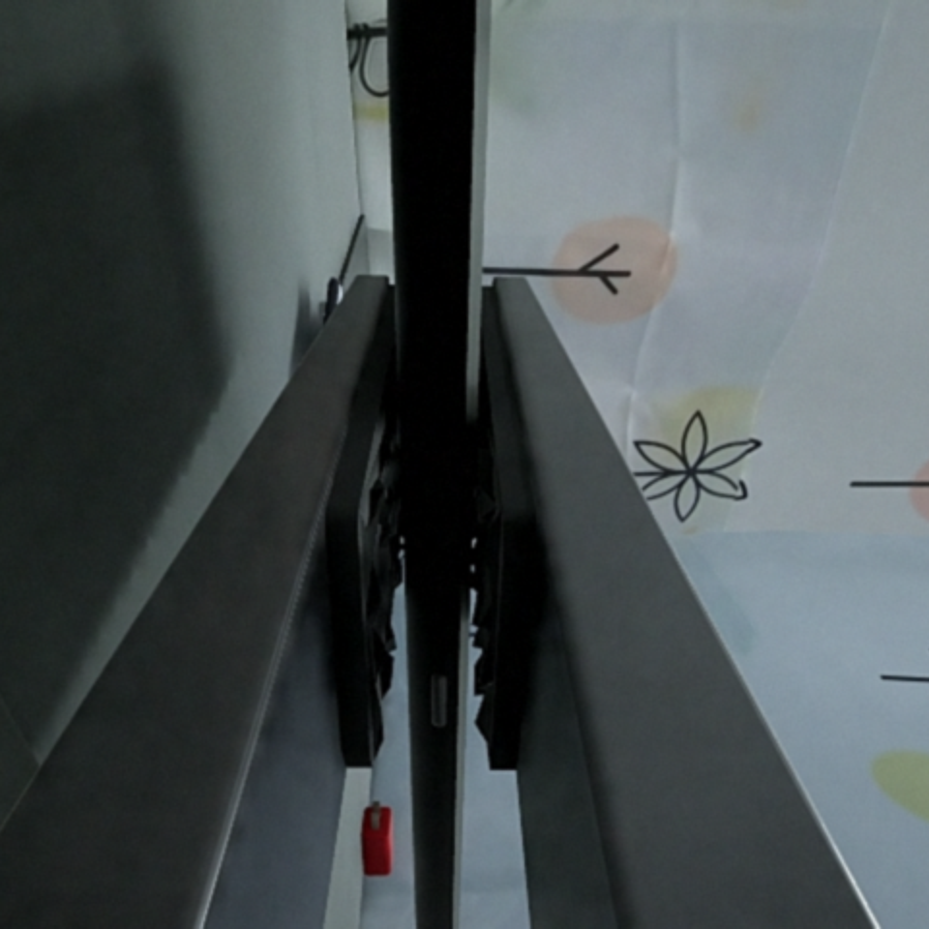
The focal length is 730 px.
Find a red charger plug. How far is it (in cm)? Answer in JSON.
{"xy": [372, 833], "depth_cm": 64.3}
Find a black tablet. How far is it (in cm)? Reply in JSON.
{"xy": [426, 109], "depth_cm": 4.4}
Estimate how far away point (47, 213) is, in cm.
14.2
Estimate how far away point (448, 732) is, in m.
0.077
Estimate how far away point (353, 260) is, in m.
0.568
